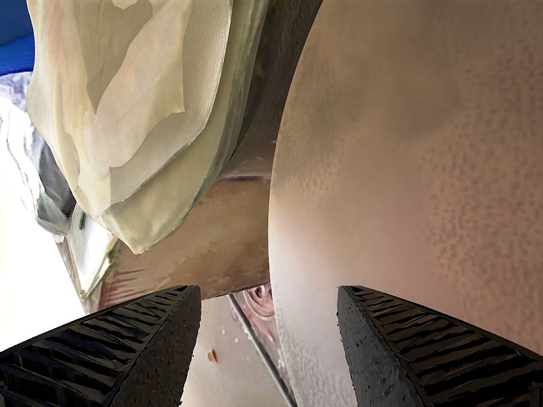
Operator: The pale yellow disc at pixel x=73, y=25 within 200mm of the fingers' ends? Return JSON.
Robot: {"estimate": false}
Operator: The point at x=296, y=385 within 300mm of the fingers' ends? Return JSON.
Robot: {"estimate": true}
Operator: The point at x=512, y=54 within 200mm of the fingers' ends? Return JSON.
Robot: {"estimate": true}
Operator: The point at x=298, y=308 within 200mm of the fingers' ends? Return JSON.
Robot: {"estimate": true}
